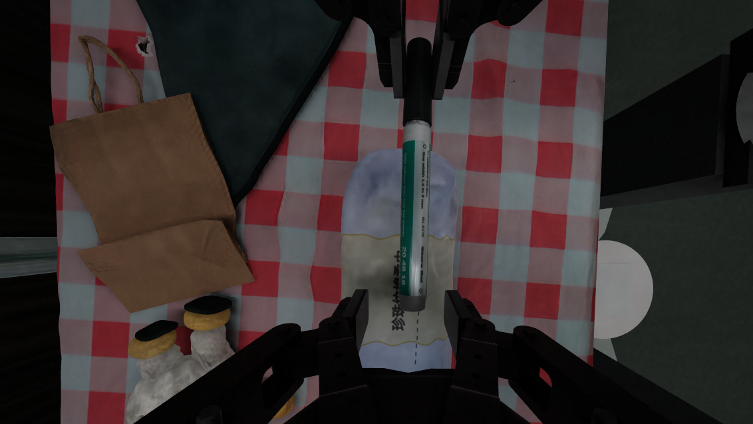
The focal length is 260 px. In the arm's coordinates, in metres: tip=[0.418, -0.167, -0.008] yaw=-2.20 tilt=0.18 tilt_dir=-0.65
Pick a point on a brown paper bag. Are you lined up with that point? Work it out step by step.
Brown paper bag: at (171, 172)
Where the gripper would land: (405, 294)
Offset right in the picture ≈ -0.251 m
Offset up in the picture ≈ 0.107 m
Picture right, in the arm's axes = (cos(yaw), sin(yaw)) = (cos(-2.20), sin(-2.20)) = (-0.589, -0.808)
Picture up, in the arm's axes = (-sin(yaw), cos(yaw)) = (0.808, -0.589)
Move = offset right × picture right + offset up × picture up = -0.251 × (-0.589, -0.808) + 0.107 × (0.808, -0.589) = (0.234, 0.140) m
New position = tip + move = (0.418, -0.167) + (0.234, 0.140) = (0.652, -0.027) m
Distance to move = √(0.234² + 0.140²) = 0.273 m
Lined up (within 0.02 m)? 0.273 ≥ 0.02, so no
